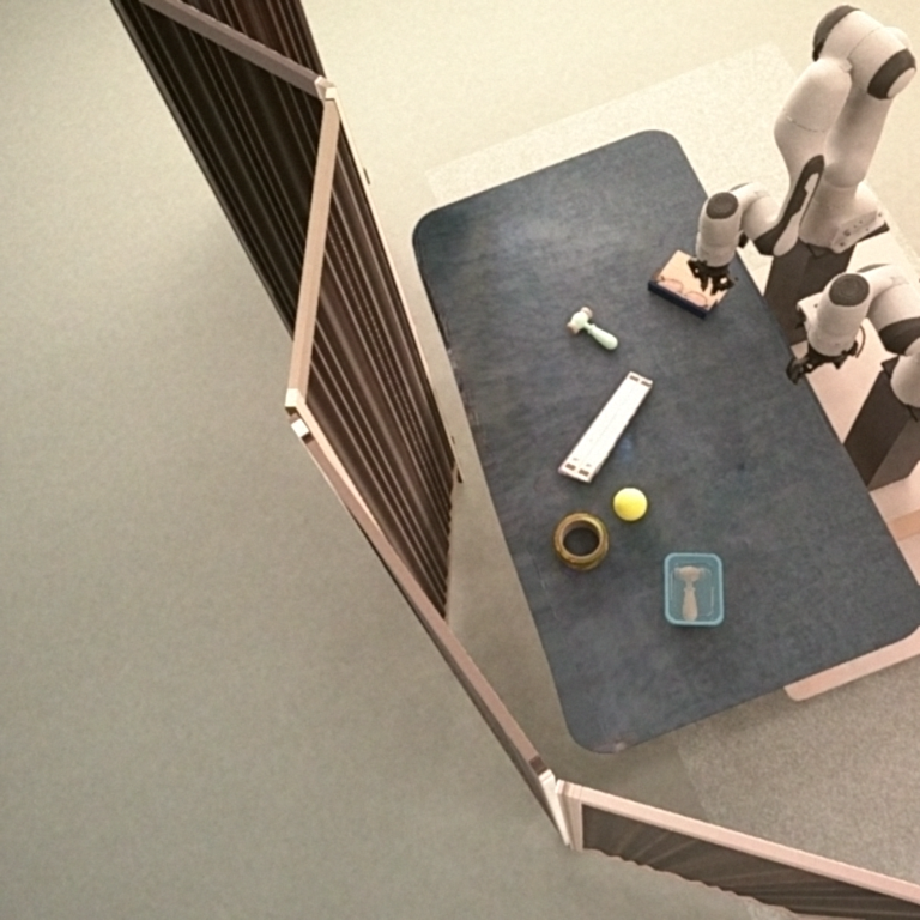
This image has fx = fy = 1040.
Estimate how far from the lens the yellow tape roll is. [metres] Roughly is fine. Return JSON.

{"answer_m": 2.4}

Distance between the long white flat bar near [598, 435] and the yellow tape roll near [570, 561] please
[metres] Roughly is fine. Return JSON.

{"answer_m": 0.3}

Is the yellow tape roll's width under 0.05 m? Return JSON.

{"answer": false}

